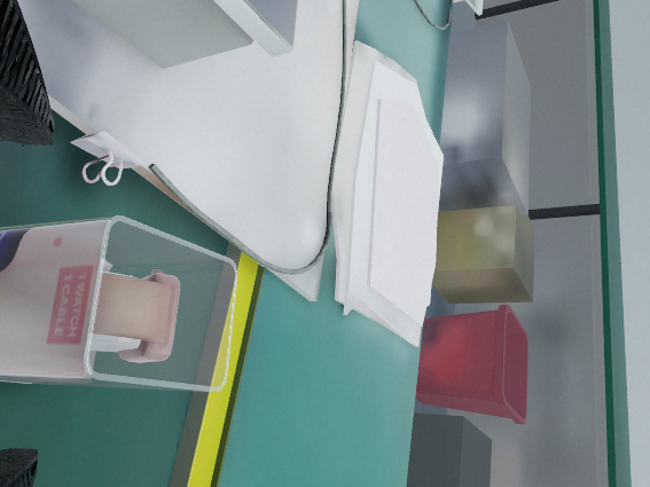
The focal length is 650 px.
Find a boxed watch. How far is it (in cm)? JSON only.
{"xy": [6, 281], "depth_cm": 26.7}
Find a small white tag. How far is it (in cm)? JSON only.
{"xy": [98, 143], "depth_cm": 38.6}
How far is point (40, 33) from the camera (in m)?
0.356
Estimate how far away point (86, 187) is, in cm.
40.9
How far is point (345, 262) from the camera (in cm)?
66.4
